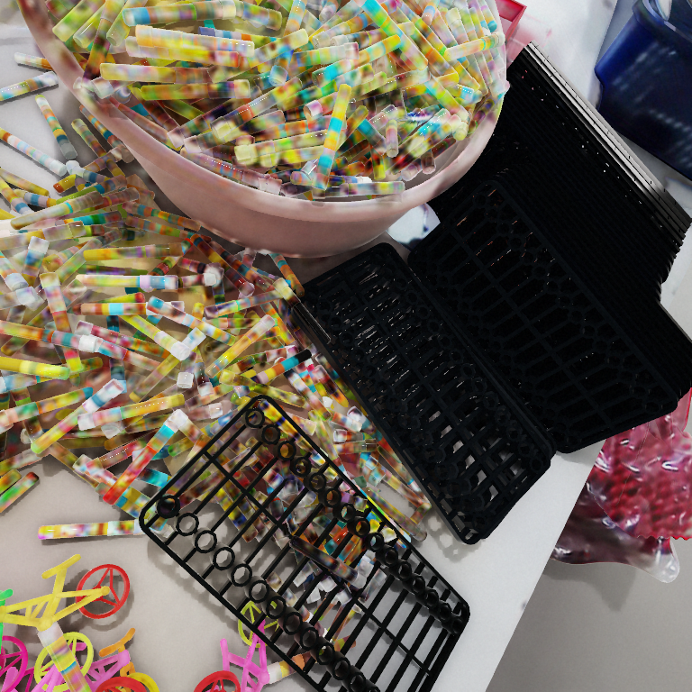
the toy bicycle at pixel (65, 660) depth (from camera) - 25 cm
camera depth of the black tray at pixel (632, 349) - 35 cm
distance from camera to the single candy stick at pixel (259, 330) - 33 cm
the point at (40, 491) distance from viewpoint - 30 cm
